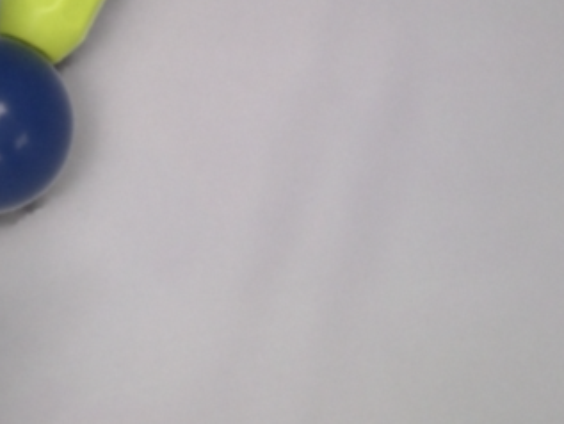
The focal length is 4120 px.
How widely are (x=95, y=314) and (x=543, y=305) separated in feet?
0.293

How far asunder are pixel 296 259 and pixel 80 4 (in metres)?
0.067

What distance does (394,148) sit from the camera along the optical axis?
32.50 inches

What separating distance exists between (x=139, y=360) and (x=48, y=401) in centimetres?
2.0

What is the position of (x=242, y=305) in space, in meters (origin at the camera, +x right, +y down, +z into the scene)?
(-0.008, 0.019, 0.816)

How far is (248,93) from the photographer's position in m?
0.825

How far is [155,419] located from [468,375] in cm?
6.3

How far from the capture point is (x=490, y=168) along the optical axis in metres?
0.826

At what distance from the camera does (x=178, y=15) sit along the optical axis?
82.7 cm

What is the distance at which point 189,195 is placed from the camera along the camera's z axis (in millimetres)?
820

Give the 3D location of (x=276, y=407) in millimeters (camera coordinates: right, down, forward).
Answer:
(-1, 38, 813)

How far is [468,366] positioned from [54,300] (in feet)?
0.273

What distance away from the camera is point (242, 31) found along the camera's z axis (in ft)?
2.716

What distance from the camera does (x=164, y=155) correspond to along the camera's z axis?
0.821m

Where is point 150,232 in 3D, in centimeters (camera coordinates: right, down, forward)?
(-2.6, 0.4, 81.8)

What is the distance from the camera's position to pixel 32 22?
0.798 metres

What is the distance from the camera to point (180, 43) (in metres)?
0.826

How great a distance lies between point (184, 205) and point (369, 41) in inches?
1.99
